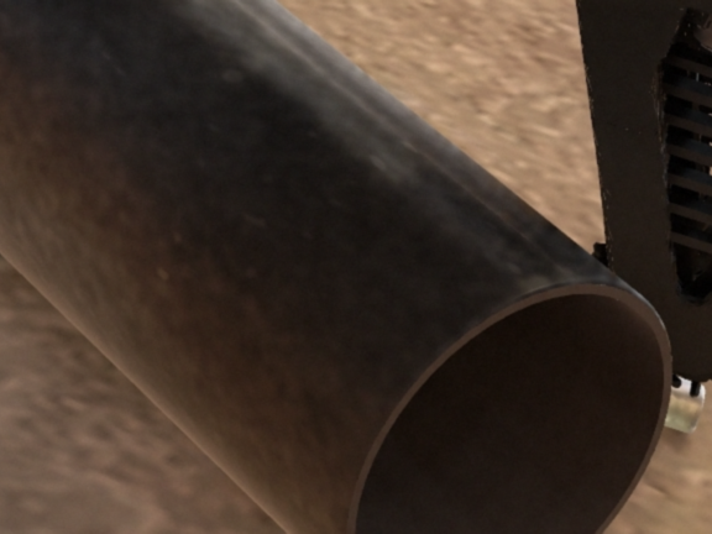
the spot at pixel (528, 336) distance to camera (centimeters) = 50.8
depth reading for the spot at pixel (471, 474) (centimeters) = 50.8
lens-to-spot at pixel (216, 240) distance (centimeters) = 47.8
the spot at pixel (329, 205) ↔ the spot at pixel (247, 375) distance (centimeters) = 2.6
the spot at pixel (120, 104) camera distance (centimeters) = 49.8
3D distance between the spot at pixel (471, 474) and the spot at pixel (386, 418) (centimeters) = 5.8
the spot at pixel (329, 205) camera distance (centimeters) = 47.3
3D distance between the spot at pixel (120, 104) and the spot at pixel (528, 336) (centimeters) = 6.9
